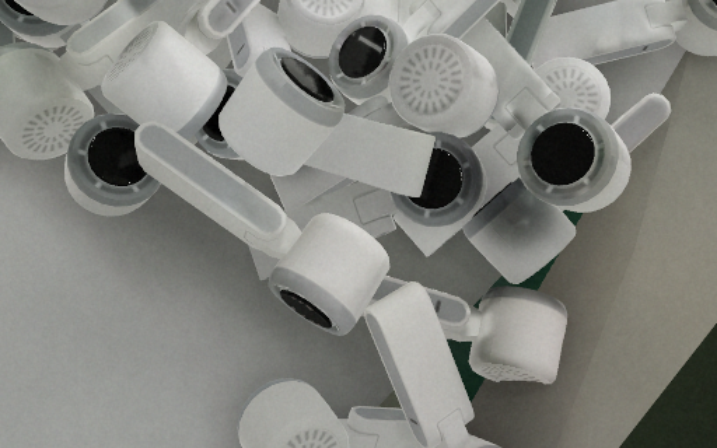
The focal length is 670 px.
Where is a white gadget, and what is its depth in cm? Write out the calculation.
Position in the image: (423, 84)
Edges: (418, 127), (441, 33)
Apparent span = sqrt((441 - 418)^2 + (127 - 33)^2) = 97 px
Physical span: about 5.6 cm
Distance = focal length * physical span / apparent span = 670 * 5.6 / 97 = 38.7 cm
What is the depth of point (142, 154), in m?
0.381
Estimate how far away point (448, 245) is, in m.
0.478
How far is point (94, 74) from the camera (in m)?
0.427
